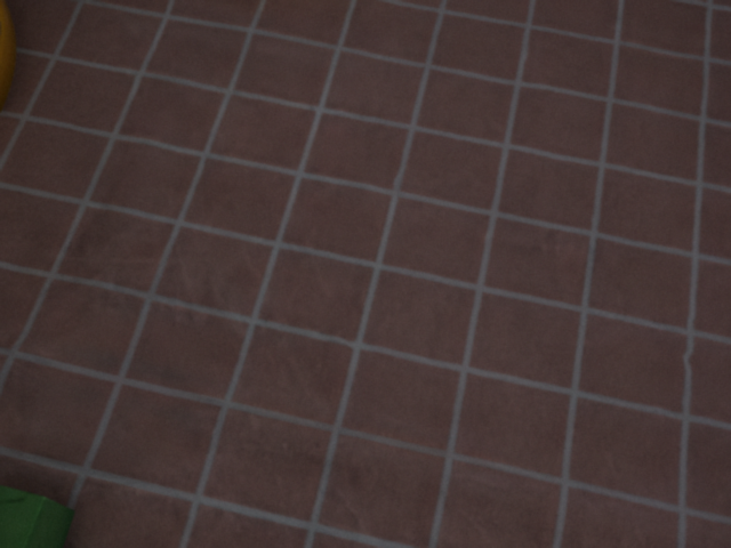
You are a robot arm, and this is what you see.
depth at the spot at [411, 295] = 0.341 metres
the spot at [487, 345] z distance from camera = 0.332 metres
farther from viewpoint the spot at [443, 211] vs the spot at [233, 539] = the spot at [443, 211]
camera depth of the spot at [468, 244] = 0.352 metres
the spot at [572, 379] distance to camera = 0.326 metres
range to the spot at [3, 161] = 0.368 metres
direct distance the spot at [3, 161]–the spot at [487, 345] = 0.247 metres
